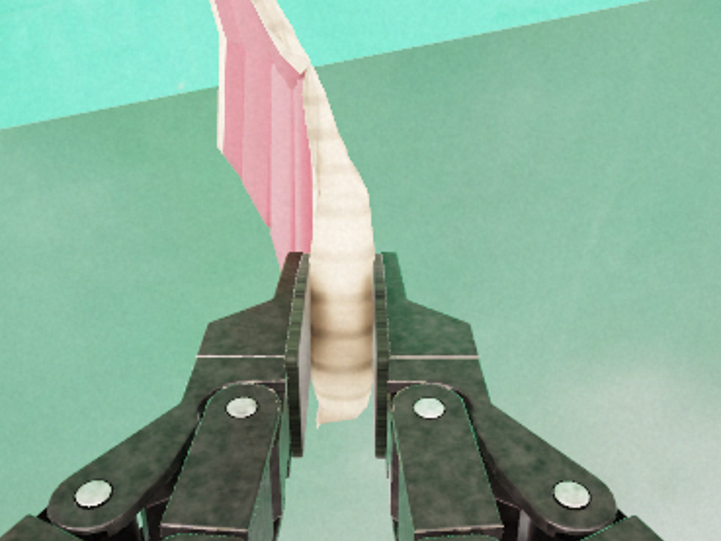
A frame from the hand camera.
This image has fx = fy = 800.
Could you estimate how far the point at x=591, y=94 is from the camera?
About 1.74 m from the camera.
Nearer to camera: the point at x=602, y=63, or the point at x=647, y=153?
Going with the point at x=602, y=63.
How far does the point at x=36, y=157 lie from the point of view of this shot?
The depth is 1.46 m.
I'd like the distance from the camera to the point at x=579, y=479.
0.10 m, roughly.
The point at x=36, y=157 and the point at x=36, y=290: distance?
About 0.36 m, straight-line.
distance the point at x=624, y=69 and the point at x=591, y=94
It comes to 0.09 m.
